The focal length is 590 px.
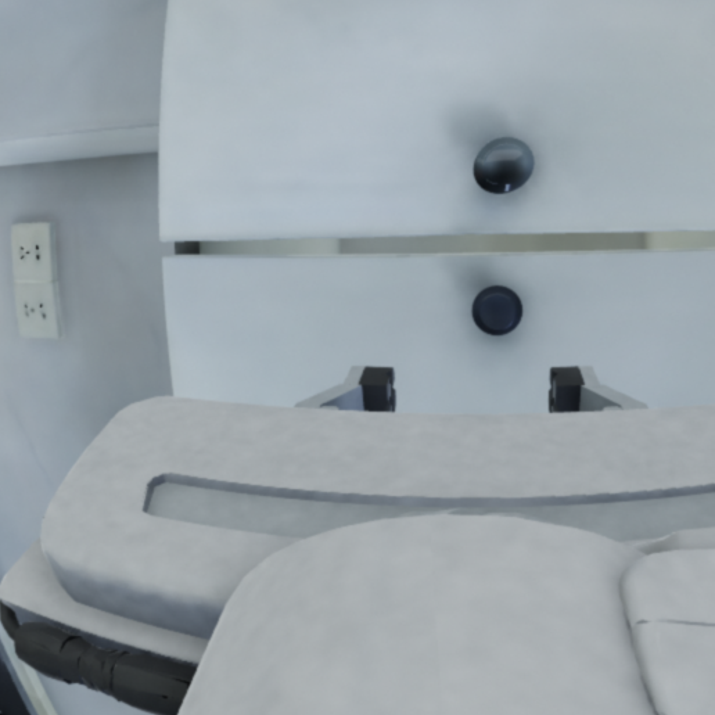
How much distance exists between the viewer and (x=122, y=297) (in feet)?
2.613

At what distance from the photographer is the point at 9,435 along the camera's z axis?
3.013 feet

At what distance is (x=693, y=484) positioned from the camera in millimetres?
114

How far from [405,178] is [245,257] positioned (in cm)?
10.0

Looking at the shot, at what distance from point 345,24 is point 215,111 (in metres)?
0.088

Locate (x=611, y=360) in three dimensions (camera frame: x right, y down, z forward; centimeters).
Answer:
(13.4, 0.5, 29.8)

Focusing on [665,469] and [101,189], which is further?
[101,189]

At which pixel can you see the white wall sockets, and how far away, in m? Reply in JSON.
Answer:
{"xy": [28, 286], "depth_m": 0.814}

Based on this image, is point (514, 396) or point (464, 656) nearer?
point (464, 656)

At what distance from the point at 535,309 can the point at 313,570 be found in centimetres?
24.9

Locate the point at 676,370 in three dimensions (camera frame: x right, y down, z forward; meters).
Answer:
(0.172, 0.013, 0.291)

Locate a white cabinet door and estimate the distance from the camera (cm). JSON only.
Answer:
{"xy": [362, 54], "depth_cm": 28.4}

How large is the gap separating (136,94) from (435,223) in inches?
15.76

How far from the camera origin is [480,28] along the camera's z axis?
0.267 meters

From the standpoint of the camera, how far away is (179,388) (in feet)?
1.172

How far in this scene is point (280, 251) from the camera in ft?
1.617

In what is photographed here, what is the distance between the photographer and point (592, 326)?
0.295 meters

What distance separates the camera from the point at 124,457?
0.467 ft
